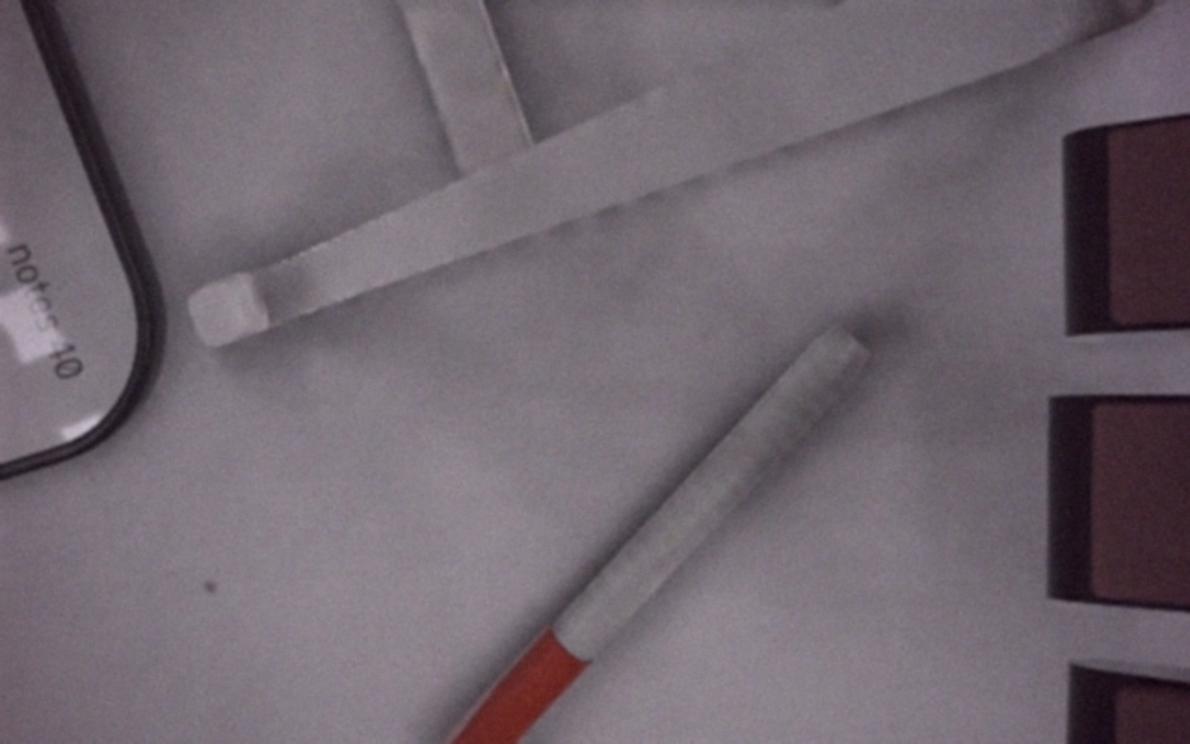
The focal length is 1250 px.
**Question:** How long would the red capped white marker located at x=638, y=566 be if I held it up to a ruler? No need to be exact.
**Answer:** approx. 8cm

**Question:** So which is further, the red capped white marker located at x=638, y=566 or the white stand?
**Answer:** the red capped white marker

